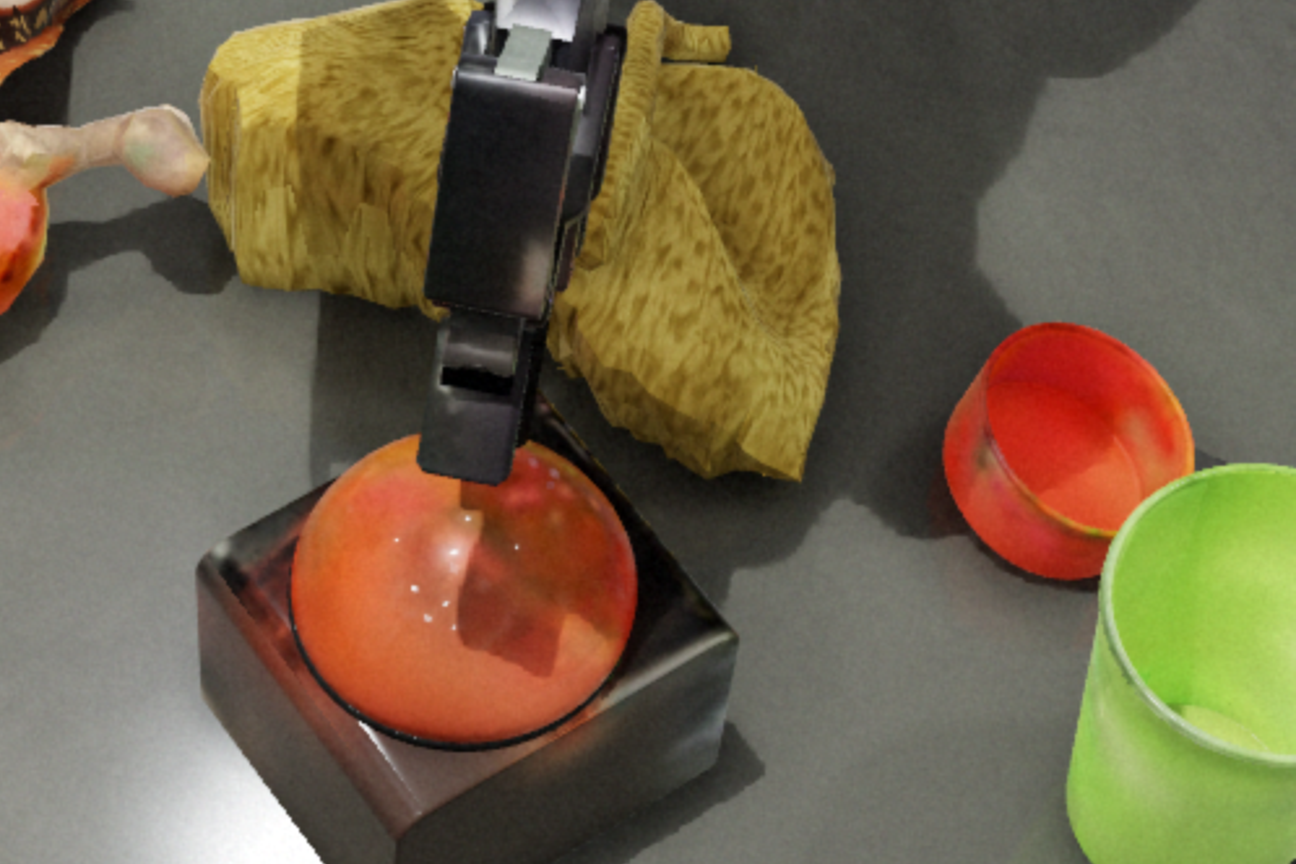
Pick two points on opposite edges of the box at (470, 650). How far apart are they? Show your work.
True size ≈ 12.8 cm
Edge pixels: (260, 778), (658, 537)
Size in the image = sqrt((658 - 260)^2 + (778 - 537)^2) = 465 px
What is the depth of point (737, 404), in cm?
105.2
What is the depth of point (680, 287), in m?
1.046
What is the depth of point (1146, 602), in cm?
99.8
